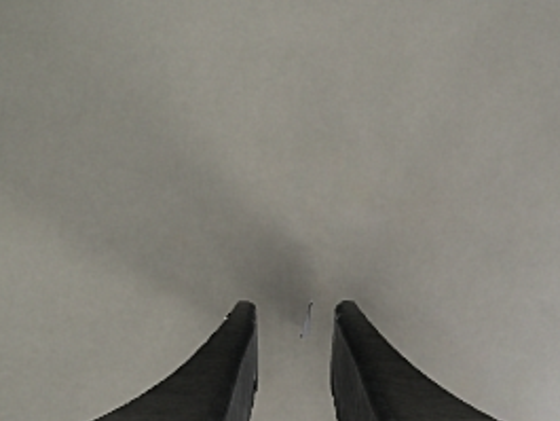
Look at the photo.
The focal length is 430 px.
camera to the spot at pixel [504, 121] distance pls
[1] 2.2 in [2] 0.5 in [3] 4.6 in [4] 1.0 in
3
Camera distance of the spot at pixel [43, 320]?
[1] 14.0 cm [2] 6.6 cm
1
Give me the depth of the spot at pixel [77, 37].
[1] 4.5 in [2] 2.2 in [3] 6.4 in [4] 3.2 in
1
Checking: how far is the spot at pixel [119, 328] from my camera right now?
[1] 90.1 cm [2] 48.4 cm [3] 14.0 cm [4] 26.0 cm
3
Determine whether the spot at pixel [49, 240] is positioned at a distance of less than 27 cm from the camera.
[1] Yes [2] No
1
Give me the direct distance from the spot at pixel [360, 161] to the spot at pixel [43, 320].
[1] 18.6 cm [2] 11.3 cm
2
